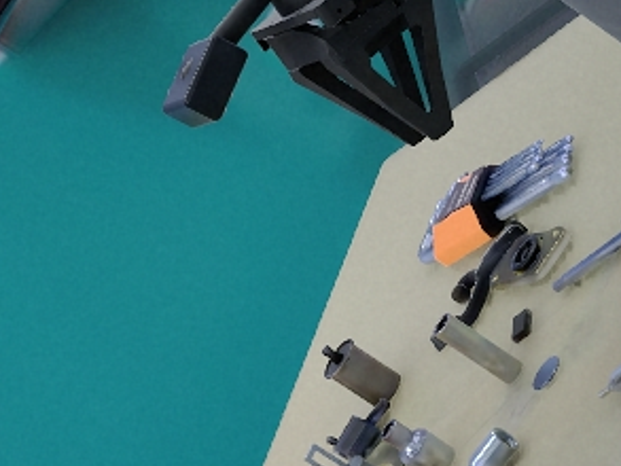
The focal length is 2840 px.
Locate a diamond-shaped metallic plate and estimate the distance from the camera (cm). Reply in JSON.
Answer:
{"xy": [533, 265], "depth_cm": 157.3}

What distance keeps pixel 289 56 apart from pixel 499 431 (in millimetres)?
236

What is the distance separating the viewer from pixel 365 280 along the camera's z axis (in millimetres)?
1833

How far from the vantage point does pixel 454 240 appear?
5.532ft

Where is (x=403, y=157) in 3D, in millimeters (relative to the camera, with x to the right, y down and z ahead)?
(63, -51, 1913)

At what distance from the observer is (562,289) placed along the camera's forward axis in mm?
1531

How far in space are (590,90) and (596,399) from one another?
311mm

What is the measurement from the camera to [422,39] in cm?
151.2

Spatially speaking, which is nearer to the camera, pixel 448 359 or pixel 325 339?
pixel 448 359

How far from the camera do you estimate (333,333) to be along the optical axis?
5.991ft

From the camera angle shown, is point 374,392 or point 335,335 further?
point 335,335

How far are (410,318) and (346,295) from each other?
13.5cm

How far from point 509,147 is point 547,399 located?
1.005 feet

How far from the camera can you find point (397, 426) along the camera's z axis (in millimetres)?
1524

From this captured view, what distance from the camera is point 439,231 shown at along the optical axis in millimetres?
1696

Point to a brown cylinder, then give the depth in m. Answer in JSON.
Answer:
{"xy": [363, 378], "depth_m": 1.659}

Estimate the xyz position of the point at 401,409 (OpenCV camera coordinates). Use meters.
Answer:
(0.053, 0.102, 1.642)

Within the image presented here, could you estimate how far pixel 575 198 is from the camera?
62.98 inches

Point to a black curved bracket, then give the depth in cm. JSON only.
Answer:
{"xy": [460, 297], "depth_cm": 164.2}

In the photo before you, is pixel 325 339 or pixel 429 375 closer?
pixel 429 375
